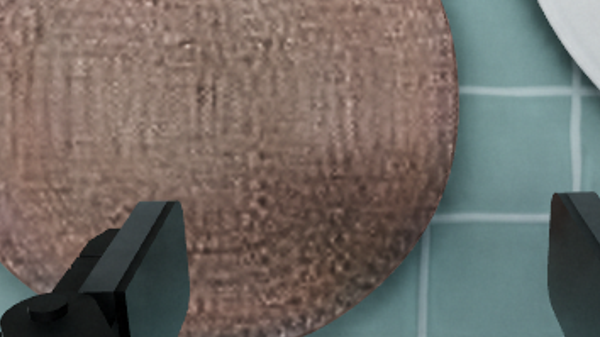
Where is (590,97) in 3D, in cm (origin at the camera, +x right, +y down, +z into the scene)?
(9.0, -2.2, 25.9)

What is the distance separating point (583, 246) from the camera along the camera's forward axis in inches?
5.07

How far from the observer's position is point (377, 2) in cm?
25.7

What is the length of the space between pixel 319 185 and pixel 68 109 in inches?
3.16

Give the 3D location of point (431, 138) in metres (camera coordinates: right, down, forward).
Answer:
(0.040, -0.009, 0.256)

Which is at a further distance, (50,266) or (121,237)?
(50,266)

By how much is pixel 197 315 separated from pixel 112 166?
5.2 centimetres

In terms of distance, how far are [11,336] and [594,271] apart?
8.0 cm

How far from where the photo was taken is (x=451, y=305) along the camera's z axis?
263mm

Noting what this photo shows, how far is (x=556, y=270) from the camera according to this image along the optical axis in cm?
14.8

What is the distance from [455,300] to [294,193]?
0.060m

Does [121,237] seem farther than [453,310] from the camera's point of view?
No

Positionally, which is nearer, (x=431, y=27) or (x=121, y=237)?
(x=121, y=237)

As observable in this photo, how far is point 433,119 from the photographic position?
0.255 metres

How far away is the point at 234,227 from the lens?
0.261 m

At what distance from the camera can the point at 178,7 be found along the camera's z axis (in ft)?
0.859

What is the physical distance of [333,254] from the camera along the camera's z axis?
0.259m
